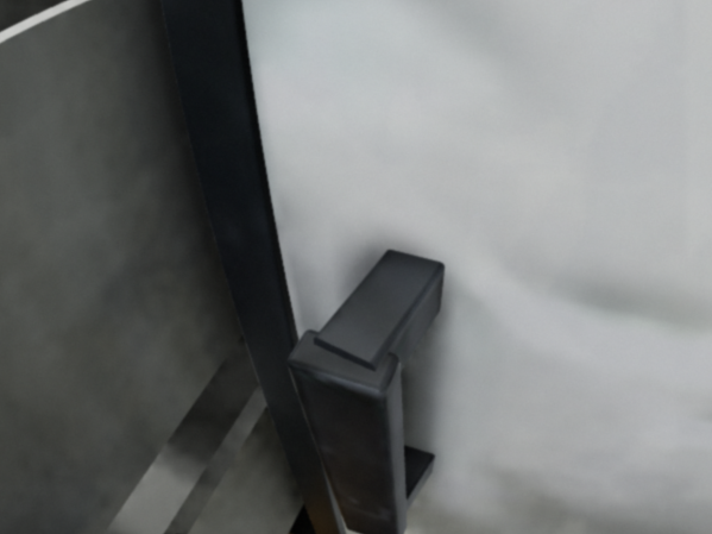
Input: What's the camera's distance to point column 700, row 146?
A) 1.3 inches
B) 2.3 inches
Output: B
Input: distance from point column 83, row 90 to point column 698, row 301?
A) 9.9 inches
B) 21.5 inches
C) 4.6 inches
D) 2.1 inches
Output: C
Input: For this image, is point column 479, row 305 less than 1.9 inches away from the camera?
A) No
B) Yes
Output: A
